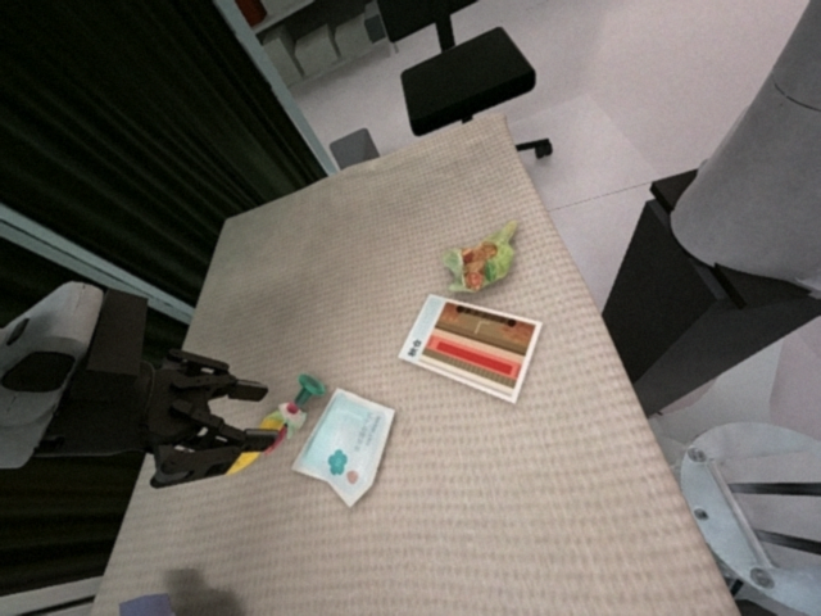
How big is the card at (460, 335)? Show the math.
Physical span ≈ 13.8 cm
Opposite edges: (416, 318), (528, 363)
Span in the image = √((528 - 416)² + (363 - 318)²) = 121 px
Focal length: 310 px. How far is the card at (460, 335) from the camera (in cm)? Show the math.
Distance from the camera = focal length × physical span / span in the image = 310 × 13.8 / 121 = 35.4 cm
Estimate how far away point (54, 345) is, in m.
0.179
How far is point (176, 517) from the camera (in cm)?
36.8
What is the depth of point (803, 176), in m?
0.216
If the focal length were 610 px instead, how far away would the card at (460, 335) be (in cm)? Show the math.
Distance from the camera = focal length × physical span / span in the image = 610 × 13.8 / 121 = 69.6 cm
